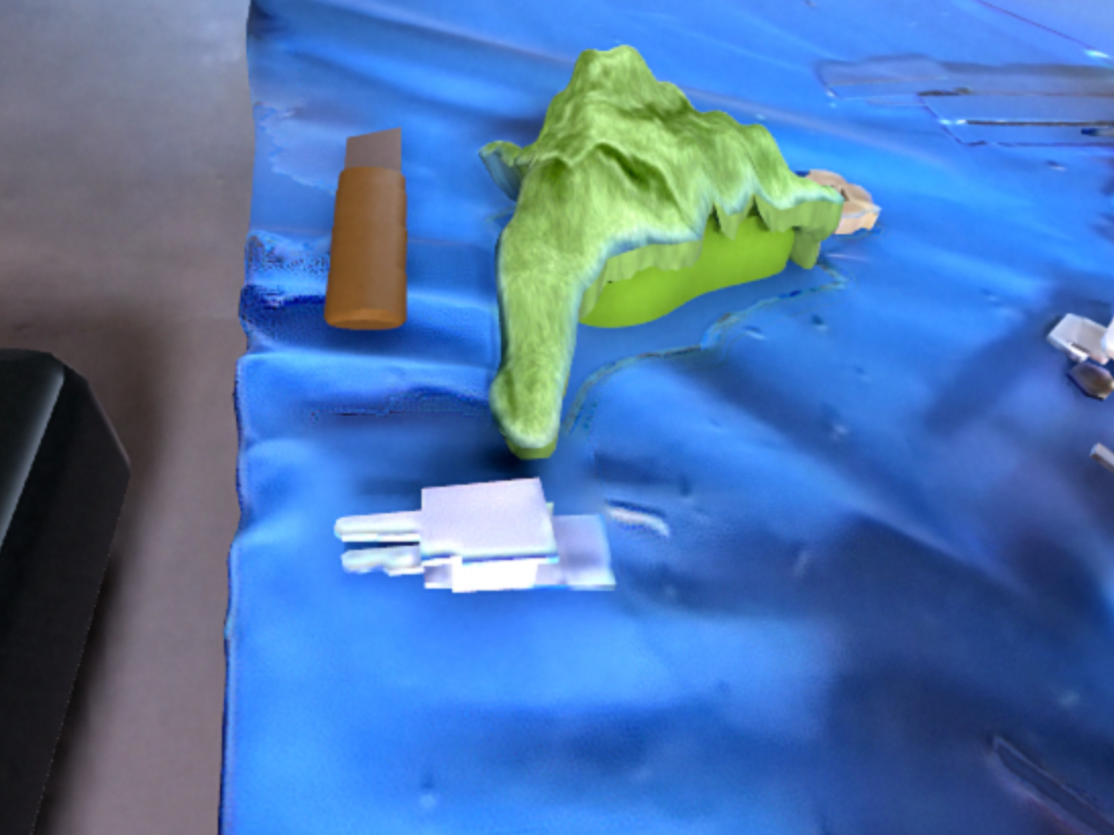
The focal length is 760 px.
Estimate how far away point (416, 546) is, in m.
0.146
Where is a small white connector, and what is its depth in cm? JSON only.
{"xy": [518, 530], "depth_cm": 13.7}
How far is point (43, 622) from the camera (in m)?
0.574
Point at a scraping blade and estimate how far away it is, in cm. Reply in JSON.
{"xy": [365, 261], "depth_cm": 18.8}
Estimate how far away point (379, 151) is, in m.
0.222
